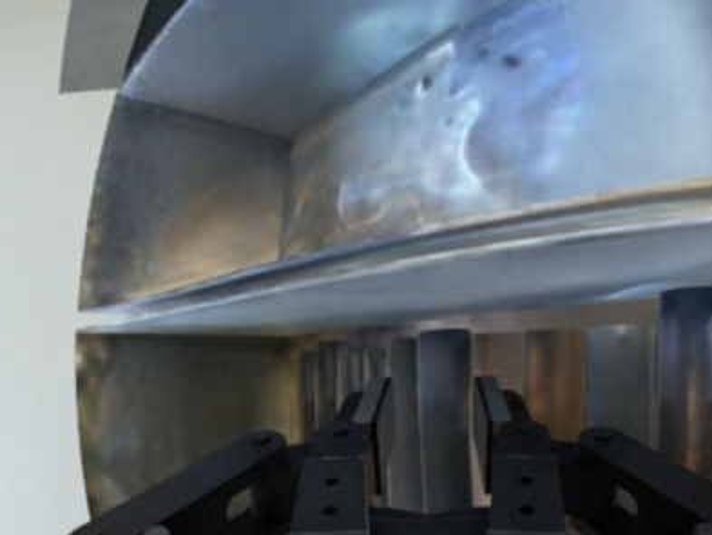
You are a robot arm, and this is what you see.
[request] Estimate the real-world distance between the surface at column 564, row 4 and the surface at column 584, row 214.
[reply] It's about 13cm.
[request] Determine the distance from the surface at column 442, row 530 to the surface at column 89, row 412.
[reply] They're about 23cm apart.
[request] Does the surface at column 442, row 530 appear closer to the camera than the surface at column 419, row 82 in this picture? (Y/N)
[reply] Y
